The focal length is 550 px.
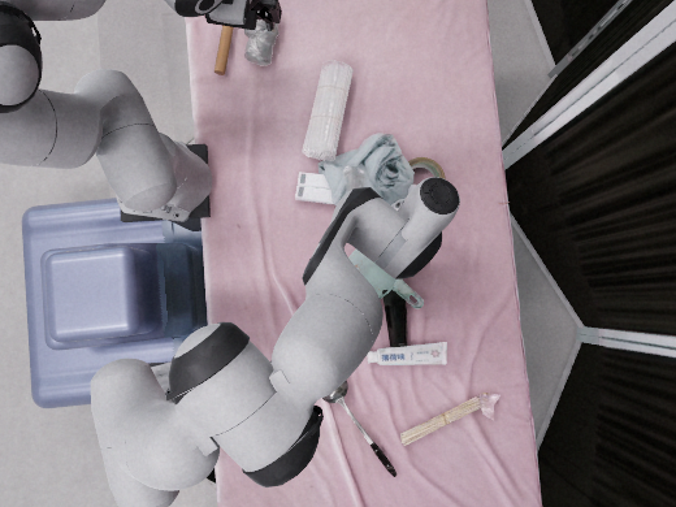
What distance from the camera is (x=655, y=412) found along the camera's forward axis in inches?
54.71

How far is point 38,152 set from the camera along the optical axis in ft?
2.42

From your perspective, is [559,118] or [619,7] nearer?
[559,118]

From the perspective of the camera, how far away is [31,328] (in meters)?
1.62

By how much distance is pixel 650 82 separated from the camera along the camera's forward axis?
1.01m

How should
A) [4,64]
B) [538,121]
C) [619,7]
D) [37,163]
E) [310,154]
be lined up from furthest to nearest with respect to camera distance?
[619,7] → [538,121] → [310,154] → [37,163] → [4,64]

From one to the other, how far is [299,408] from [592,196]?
1086mm

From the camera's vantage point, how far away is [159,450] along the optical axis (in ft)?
2.12

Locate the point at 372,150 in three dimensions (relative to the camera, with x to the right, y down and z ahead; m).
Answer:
(0.080, -0.240, 1.277)

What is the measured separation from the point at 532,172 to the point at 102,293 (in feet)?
4.07

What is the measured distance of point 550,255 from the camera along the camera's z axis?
73.87 inches

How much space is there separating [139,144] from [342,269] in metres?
0.41

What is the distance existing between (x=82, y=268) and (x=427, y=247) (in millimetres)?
806

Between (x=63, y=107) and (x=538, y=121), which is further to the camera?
(x=538, y=121)

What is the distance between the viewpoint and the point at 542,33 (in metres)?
2.02

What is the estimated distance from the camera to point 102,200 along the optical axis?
1.66 meters

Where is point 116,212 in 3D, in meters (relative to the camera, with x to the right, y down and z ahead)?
(-0.659, -0.122, 1.626)

